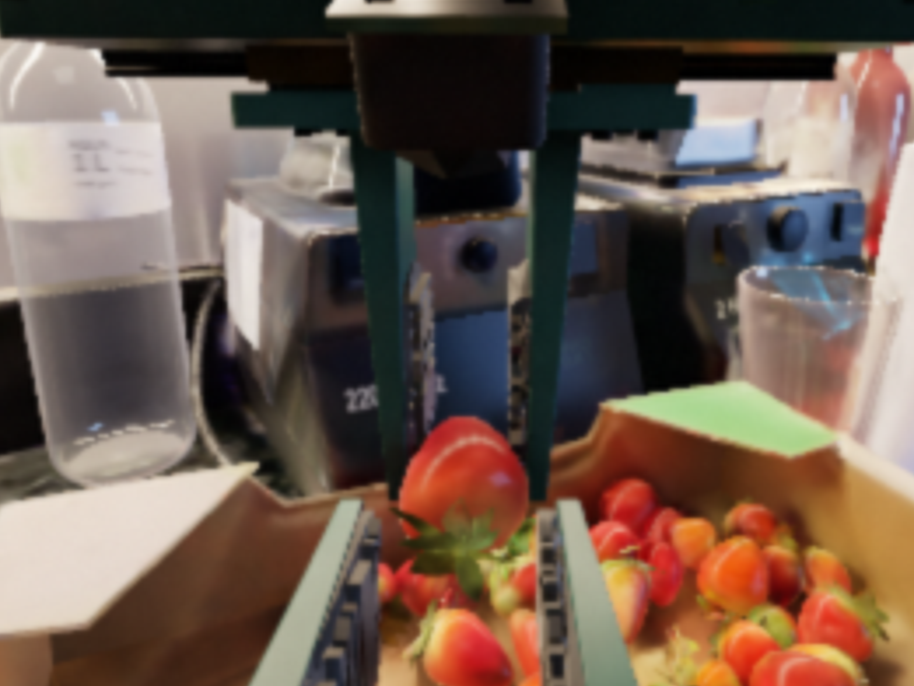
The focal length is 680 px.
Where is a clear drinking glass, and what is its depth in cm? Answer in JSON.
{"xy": [807, 320], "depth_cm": 32.5}
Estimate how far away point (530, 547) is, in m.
0.296
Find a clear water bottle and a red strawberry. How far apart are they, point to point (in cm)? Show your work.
Clear water bottle: at (50, 120), depth ≈ 33.8 cm
Red strawberry: at (485, 460), depth ≈ 13.1 cm
Gap in the image plane ≈ 24.8 cm
Depth gap = 33.8 - 13.1 = 20.7 cm
Total distance = √(gap in the image plane² + depth gap²) = √(24.8² + 20.7²) = 32.3 cm
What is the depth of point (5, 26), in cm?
10.8
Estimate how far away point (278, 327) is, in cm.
34.3
